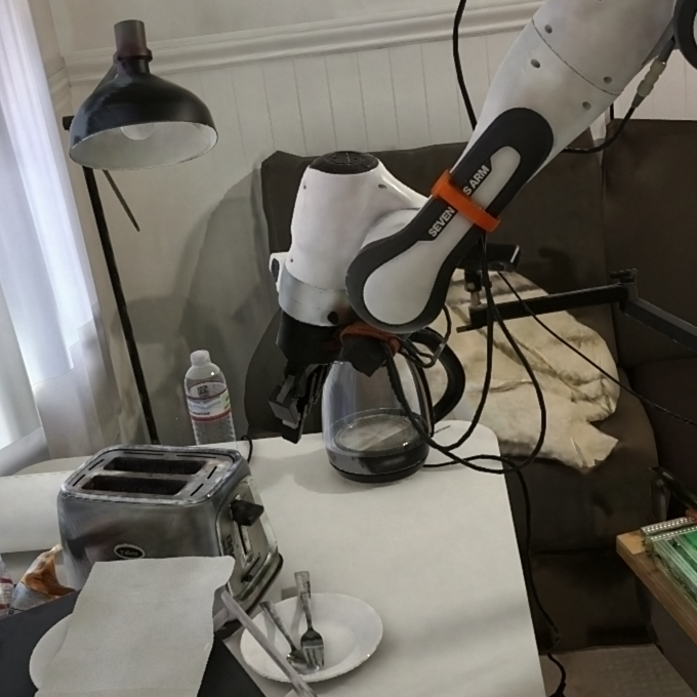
what is distance between the floor lamp located at <117, 117> and the white paper towel located at <156, 694>

0.78 metres

Which is closest to the camera between the floor lamp located at <117, 117> and the clear water bottle located at <210, 416>?

the floor lamp

How far does the camera sit from the silver fork located at <309, 637>?

1.43 metres

Estimate depth: the surface at <456, 465>.

1.81 metres

